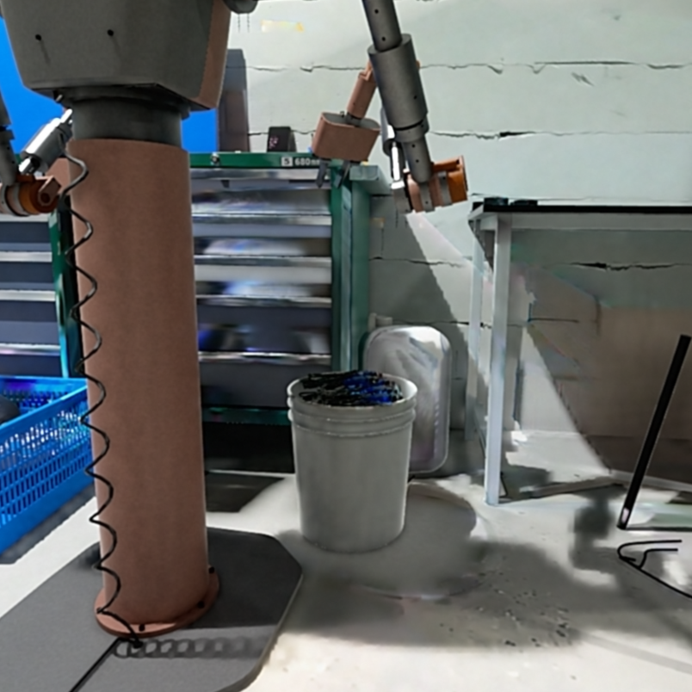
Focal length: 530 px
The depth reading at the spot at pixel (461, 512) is 133 cm.
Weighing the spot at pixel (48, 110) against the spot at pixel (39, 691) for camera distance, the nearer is the spot at pixel (39, 691).
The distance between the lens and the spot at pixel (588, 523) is 127 cm.
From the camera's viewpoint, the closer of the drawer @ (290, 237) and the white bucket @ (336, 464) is the white bucket.
